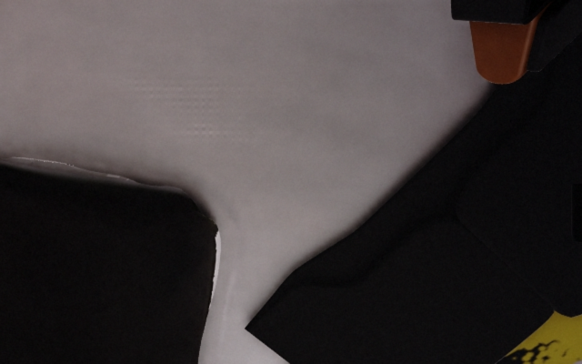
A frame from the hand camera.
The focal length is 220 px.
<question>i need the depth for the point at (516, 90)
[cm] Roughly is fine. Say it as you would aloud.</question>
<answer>eleven centimetres</answer>
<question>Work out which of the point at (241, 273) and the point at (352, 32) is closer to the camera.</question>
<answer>the point at (352, 32)</answer>
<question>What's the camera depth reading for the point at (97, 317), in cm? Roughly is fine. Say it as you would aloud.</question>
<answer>fourteen centimetres</answer>
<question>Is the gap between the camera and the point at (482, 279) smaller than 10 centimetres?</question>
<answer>no</answer>
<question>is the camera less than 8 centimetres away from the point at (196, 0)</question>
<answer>no</answer>
